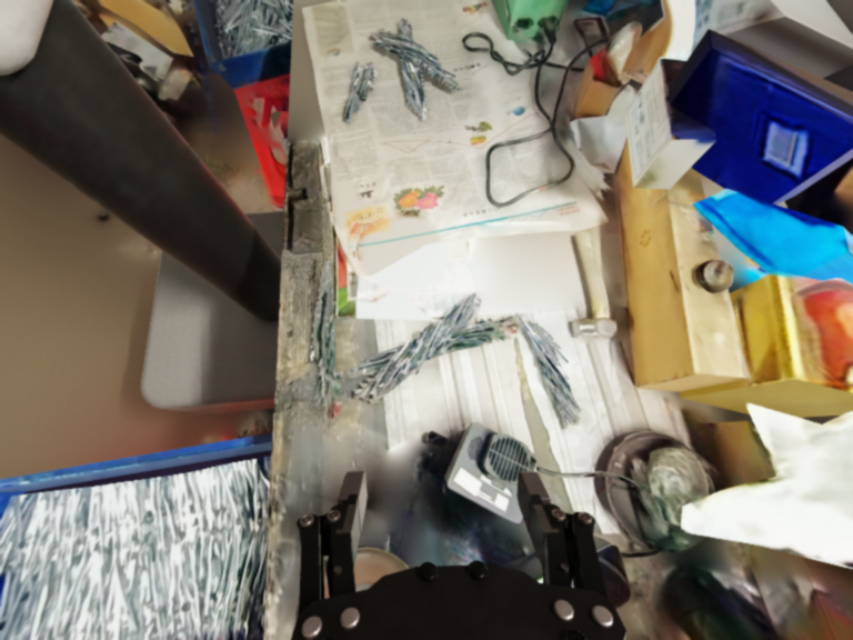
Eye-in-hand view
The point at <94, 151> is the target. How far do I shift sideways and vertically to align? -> Left by 32.5 cm; up by 18.3 cm.
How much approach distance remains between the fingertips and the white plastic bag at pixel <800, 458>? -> 11.9 cm.
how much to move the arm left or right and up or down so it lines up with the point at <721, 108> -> Right by 25.5 cm; up by 21.3 cm.
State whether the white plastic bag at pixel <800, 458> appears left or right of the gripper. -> Right.
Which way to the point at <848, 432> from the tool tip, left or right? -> Right.
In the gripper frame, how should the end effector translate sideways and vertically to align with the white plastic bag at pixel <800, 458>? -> Right by 31.7 cm; down by 7.9 cm.
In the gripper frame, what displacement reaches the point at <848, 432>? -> Right by 34.1 cm; down by 4.9 cm; forward by 11.2 cm.
